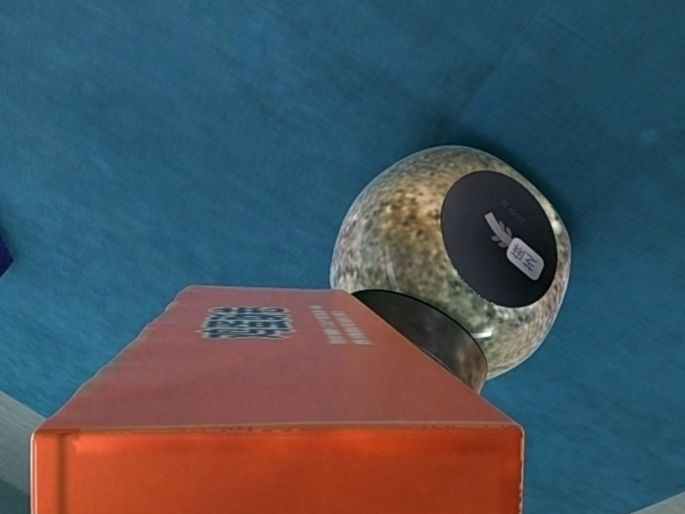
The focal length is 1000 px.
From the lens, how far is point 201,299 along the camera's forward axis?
0.883 feet

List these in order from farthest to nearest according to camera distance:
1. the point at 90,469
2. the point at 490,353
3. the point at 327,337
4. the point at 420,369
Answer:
the point at 490,353
the point at 327,337
the point at 420,369
the point at 90,469

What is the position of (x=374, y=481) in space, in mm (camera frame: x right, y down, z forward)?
(3, 23, 104)

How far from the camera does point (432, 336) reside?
1.203ft

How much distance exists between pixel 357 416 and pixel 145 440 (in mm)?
23

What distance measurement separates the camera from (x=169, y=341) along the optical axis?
178 millimetres

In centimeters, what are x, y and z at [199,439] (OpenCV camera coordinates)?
(-1.5, 1.9, 10.3)

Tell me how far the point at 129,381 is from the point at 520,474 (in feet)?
0.180

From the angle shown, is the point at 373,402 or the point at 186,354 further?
the point at 186,354

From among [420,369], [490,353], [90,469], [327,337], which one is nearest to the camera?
[90,469]

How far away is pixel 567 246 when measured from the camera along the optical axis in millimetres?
413

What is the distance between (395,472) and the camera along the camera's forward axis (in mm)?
105

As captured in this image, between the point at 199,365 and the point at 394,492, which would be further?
the point at 199,365

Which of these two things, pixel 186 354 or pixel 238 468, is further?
pixel 186 354

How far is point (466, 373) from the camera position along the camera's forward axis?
37.2 centimetres

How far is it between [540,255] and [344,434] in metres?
0.309

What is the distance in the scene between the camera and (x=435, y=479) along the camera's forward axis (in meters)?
0.105

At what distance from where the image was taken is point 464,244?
384 millimetres

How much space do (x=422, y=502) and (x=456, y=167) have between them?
300mm

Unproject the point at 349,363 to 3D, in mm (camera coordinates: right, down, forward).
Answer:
(1, 16, 153)

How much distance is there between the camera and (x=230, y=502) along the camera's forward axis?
10.3 cm

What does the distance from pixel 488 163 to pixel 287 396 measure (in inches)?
11.54
